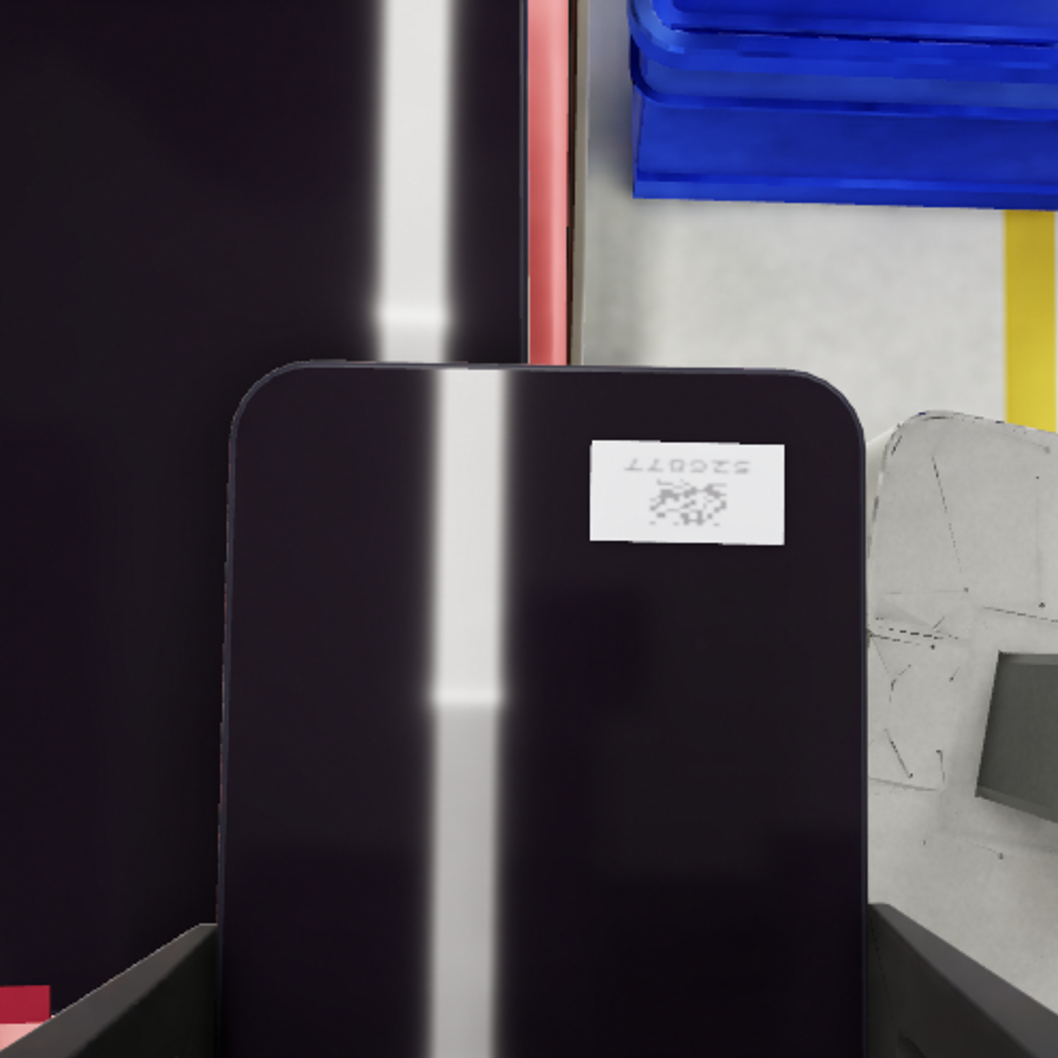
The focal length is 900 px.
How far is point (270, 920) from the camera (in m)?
0.104
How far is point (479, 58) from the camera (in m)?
0.131
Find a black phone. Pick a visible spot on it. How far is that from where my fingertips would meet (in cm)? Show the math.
Where the fingertips would meet: at (545, 953), depth ≈ 11.1 cm
Black phone: at (467, 977), depth ≈ 10.4 cm
Forward = object depth - fingertip depth = 10.4 - 11.1 = -0.7 cm
Right of the fingertips ≈ -0.9 cm
Down from the fingertips ≈ 0.1 cm
Straight-line distance = √(forward² + right² + down²) = √((-0.7)² + (-0.9)² + 0.1²) = 1.1 cm
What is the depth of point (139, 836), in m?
0.124
